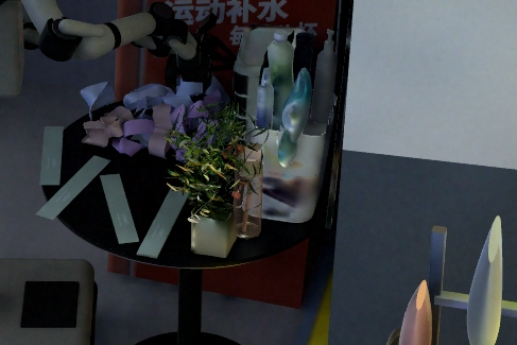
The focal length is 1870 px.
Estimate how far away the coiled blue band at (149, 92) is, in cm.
514.2
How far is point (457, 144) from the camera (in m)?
4.127
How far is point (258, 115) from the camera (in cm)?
453.5
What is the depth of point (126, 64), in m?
5.162
